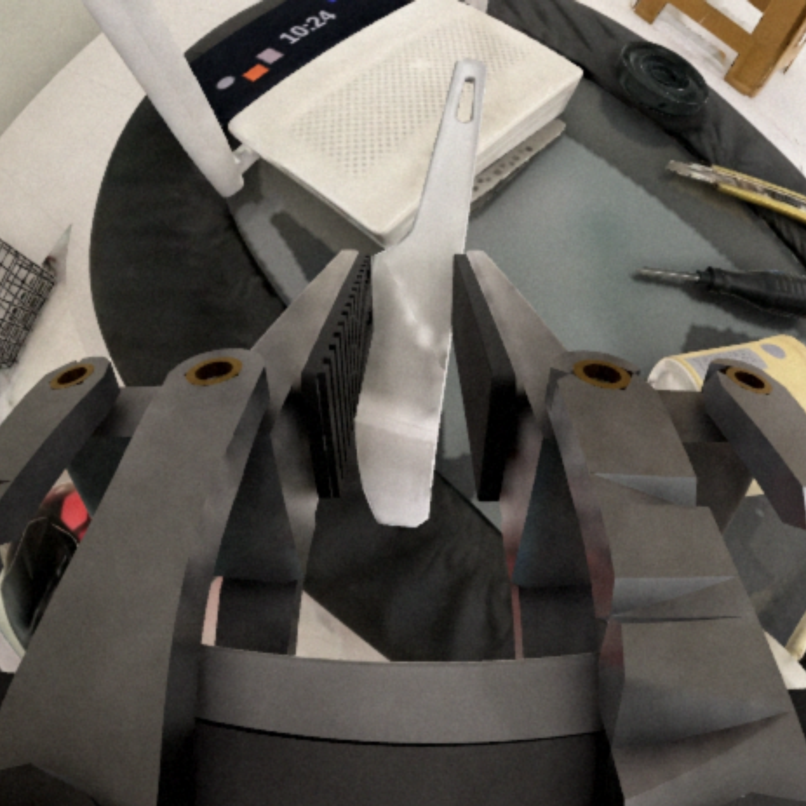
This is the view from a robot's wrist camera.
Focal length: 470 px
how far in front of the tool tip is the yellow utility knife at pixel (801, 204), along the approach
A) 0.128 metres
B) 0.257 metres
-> A)
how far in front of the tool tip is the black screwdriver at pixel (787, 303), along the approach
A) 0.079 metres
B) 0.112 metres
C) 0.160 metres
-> A)
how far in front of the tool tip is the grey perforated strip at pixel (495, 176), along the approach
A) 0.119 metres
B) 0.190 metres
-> A)
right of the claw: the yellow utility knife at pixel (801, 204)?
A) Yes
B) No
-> A)
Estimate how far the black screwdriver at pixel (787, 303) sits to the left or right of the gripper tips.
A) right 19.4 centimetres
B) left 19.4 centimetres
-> A)
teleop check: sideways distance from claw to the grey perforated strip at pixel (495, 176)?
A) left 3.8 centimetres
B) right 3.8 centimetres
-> B)
